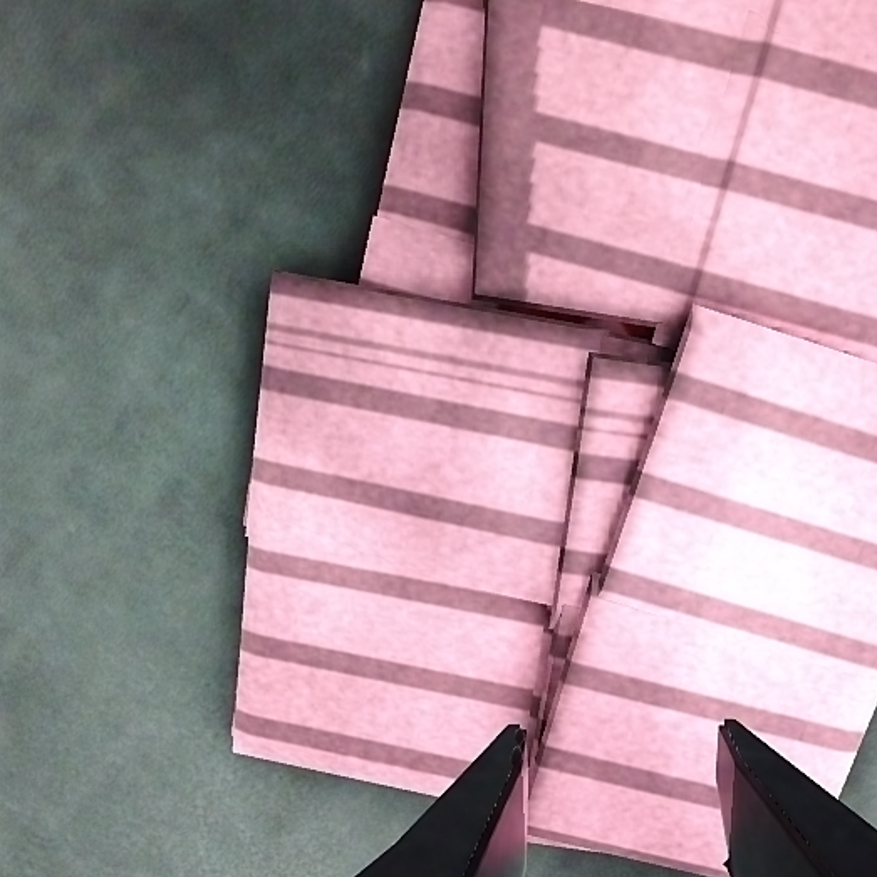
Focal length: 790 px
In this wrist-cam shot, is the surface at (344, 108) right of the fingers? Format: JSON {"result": false}
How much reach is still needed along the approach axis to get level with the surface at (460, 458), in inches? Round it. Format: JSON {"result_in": 4}
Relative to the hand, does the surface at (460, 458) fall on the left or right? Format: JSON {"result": "left"}
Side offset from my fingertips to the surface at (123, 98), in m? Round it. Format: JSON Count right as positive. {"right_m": -0.13}
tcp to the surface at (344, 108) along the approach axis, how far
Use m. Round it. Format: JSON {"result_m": 0.13}
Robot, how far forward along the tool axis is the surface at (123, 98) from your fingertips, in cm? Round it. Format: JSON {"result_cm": 14}
